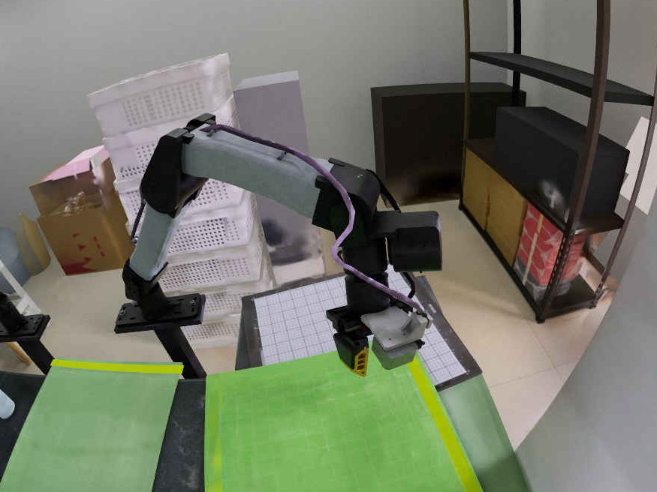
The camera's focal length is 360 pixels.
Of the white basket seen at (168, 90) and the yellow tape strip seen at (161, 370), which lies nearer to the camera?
yellow tape strip
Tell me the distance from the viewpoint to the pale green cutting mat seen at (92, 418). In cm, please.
48.6
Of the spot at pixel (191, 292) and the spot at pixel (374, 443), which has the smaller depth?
spot at pixel (374, 443)
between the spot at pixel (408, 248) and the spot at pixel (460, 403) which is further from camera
spot at pixel (460, 403)
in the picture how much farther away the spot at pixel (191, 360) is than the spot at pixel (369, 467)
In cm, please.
37.4
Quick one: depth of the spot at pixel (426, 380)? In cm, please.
51.6
